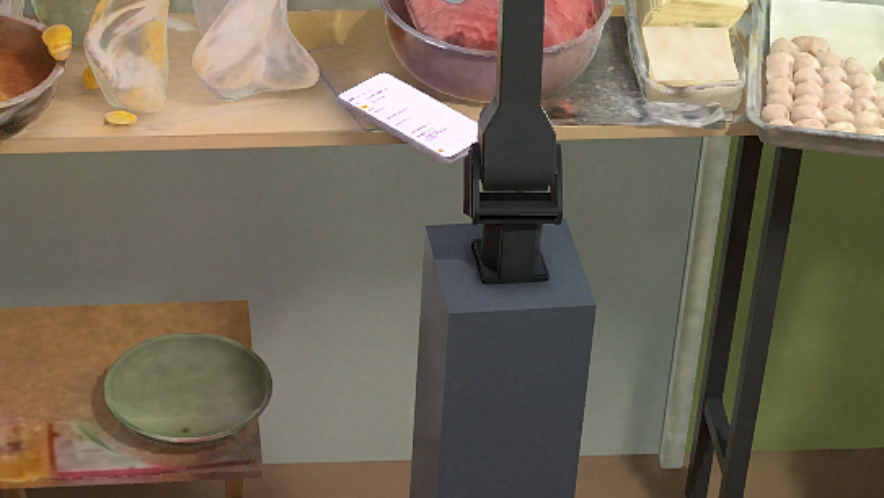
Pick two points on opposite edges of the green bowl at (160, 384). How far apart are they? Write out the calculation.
Actual span ≈ 18.7 cm
Opposite edges: (103, 390), (272, 390)
Apparent span = 272 - 103 = 169 px
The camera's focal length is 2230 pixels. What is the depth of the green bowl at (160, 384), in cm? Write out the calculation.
Distance from the camera = focal length * actual span / apparent span = 2230 * 18.7 / 169 = 246.8 cm
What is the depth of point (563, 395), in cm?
214.4
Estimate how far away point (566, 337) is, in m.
2.102
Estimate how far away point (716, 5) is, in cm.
239.2
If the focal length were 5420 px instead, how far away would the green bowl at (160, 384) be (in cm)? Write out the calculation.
Distance from the camera = focal length * actual span / apparent span = 5420 * 18.7 / 169 = 599.7 cm
